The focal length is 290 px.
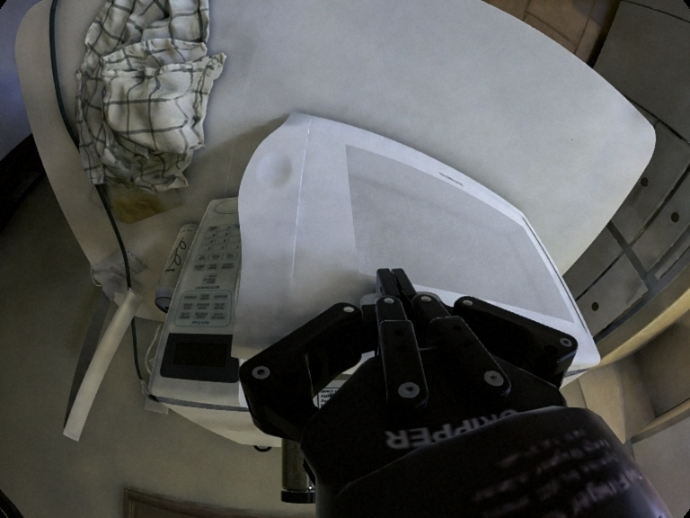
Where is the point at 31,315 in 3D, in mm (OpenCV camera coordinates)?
(-1107, 199, 596)

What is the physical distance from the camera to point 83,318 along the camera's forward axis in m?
0.661

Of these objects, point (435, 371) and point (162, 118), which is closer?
point (435, 371)

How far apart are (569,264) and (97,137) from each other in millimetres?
993

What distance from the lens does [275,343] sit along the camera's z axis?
0.097 meters

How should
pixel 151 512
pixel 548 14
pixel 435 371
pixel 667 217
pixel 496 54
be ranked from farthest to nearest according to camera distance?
pixel 548 14
pixel 667 217
pixel 151 512
pixel 496 54
pixel 435 371

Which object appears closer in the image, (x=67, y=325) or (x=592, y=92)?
(x=592, y=92)

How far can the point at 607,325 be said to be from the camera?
2.445ft

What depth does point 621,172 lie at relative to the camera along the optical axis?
0.390 meters

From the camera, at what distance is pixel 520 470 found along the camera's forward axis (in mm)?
29

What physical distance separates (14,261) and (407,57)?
5.229ft

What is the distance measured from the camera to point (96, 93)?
9.65 inches

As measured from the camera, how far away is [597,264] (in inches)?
32.24

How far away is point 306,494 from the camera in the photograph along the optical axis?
21.2 centimetres

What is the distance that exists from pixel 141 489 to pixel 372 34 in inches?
37.85

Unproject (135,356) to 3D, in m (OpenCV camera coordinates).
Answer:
(-0.432, 0.201, 0.474)

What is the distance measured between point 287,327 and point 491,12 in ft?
1.295
